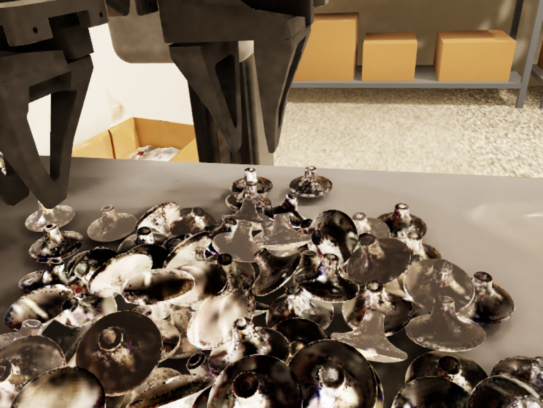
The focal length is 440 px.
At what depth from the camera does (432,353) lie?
0.173 m

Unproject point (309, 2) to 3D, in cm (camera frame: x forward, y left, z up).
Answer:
(25.7, -2.2, 11.7)

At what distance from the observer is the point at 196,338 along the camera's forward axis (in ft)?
0.555

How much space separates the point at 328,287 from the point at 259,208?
0.096m

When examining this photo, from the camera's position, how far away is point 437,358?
0.170 metres

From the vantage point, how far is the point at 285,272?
20.5 cm

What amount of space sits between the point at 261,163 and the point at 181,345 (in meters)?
0.535

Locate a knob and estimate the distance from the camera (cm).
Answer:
[53,245], 25.5 cm

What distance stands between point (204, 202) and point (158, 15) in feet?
0.900

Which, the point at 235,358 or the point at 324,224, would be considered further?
the point at 324,224

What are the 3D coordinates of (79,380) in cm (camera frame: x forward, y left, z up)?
(14.6, 6.3, -5.8)

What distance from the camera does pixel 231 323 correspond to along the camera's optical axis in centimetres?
16.6

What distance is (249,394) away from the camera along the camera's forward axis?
12.7 cm

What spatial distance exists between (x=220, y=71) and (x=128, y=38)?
26.5cm

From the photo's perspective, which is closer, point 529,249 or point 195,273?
point 195,273

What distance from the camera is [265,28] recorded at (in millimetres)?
225

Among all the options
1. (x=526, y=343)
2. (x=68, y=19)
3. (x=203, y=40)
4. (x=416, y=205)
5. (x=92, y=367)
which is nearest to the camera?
(x=92, y=367)

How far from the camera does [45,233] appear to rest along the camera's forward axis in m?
0.254
